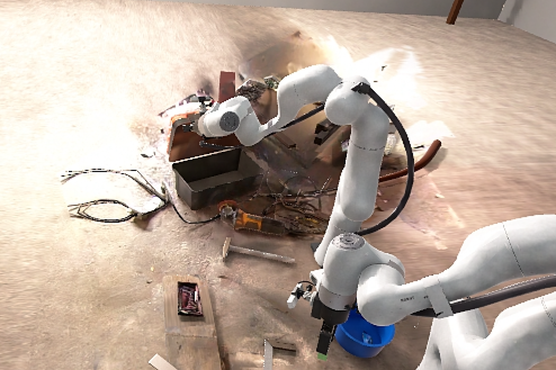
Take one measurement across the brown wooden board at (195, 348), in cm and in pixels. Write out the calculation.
Physical span: about 15.2 cm
Opposite edges: (166, 352), (218, 346)
Span in the image = sqrt((218 - 166)^2 + (352 - 346)^2) = 52 px
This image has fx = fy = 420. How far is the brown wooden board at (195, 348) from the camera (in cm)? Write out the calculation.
Distance = focal length * physical span / span in the image = 420 * 15.2 / 52 = 122.8 cm
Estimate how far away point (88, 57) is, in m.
3.10
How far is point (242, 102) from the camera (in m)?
1.44
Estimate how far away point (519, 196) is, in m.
2.12
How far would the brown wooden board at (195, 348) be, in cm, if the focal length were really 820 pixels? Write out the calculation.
Distance = focal length * physical span / span in the image = 820 * 15.2 / 52 = 239.7 cm
